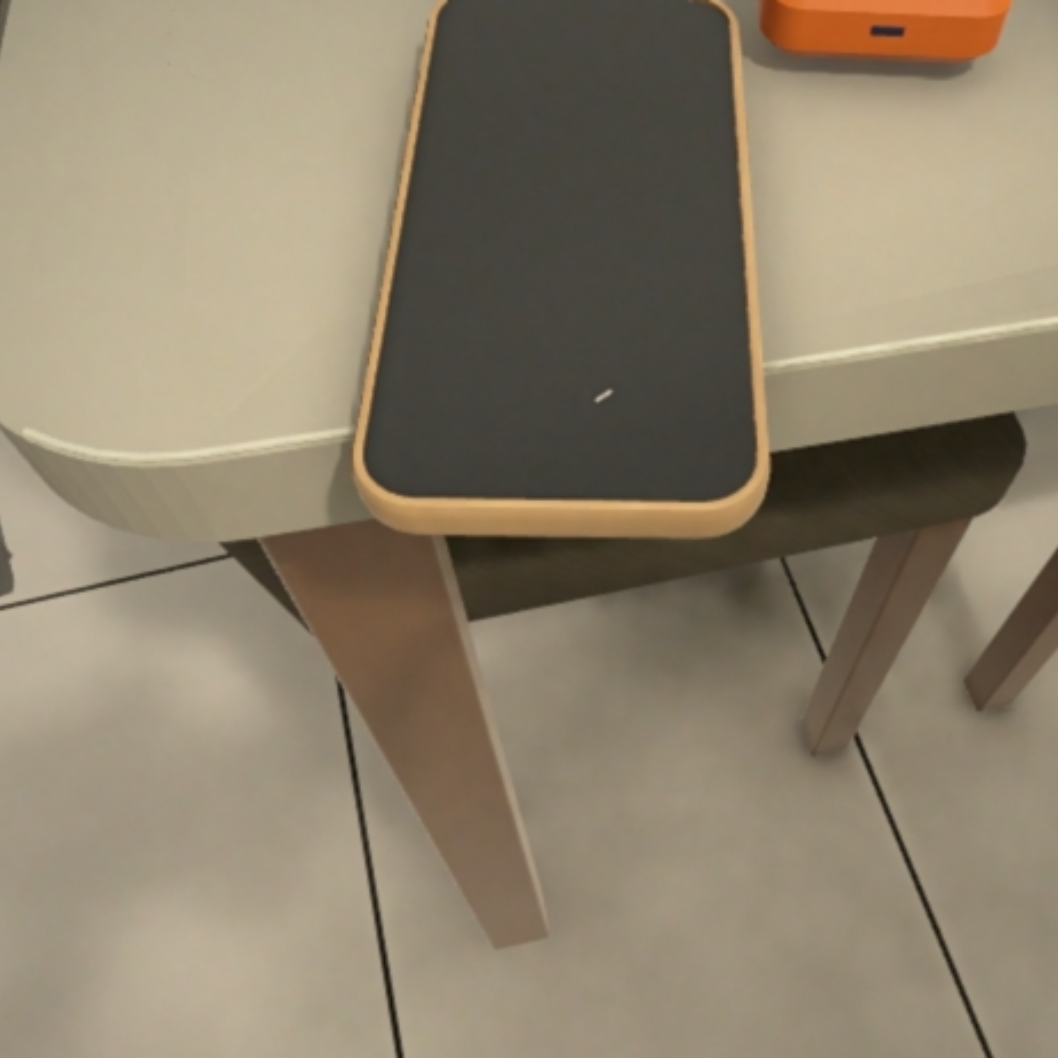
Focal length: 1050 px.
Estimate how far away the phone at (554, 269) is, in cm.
20.9
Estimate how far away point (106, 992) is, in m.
0.840
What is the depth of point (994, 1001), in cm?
85.4
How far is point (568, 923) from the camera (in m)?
0.876
